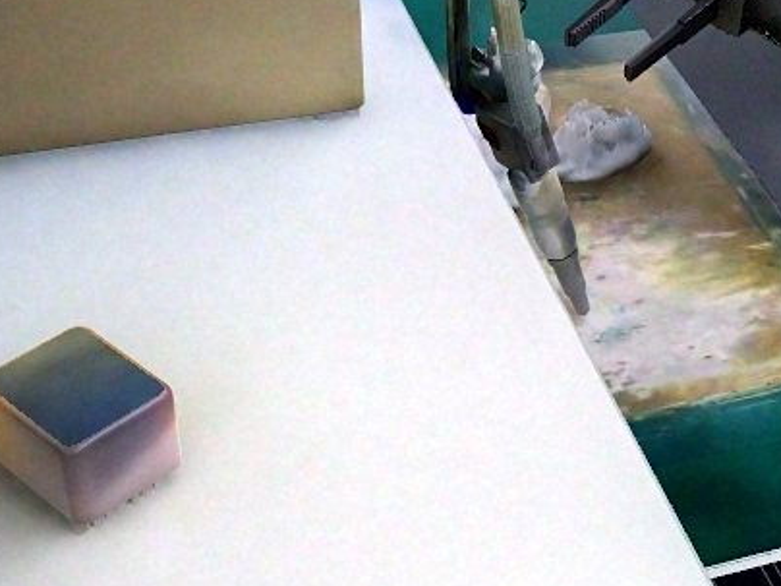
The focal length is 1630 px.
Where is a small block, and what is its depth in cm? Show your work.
Position in the image: (58, 422)
Endpoints: (34, 347), (130, 498)
Apparent size = sqrt((130 - 34)**2 + (498 - 347)**2) = 179 px
True size ~ 5.2 cm
Distance from the camera = focal length * true size / apparent size = 1630 * 5.2 / 179 = 47.4 cm
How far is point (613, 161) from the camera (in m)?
1.360
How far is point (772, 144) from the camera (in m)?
2.753
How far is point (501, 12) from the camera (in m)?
0.988
